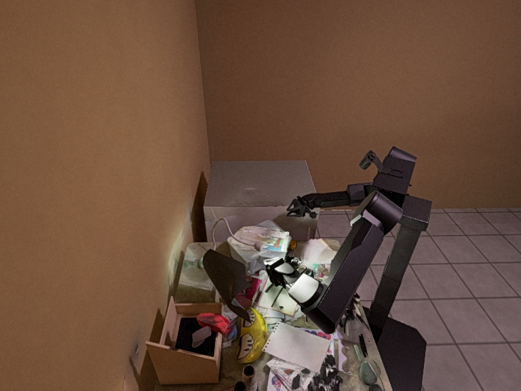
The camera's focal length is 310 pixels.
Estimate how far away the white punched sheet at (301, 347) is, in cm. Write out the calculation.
Real span ≈ 20.6 cm
Endpoints: (270, 335), (324, 357)
Span in the image = √((324 − 270)² + (357 − 335)²) = 58 px
Depth = focal length × real span ÷ span in the image = 310 × 20.6 ÷ 58 = 110.1 cm
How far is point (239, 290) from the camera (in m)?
1.011
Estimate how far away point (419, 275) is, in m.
2.457
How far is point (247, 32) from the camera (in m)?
2.219
